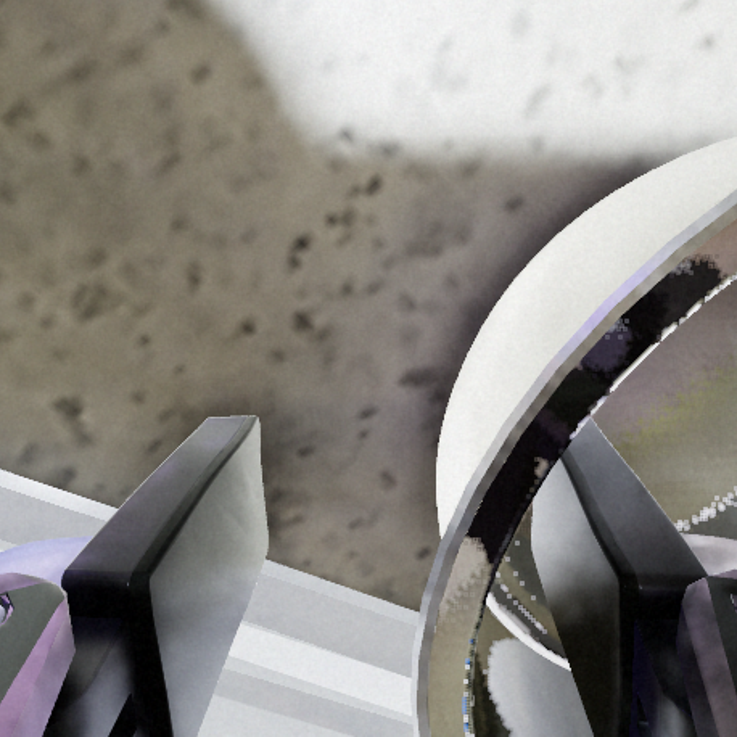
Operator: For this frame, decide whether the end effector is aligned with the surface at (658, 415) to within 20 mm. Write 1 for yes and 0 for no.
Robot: 0
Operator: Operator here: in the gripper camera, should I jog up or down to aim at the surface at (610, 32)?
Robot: up
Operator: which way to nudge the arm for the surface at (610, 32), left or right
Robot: right
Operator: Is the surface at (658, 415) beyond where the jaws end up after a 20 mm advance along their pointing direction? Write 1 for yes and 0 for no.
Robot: 0
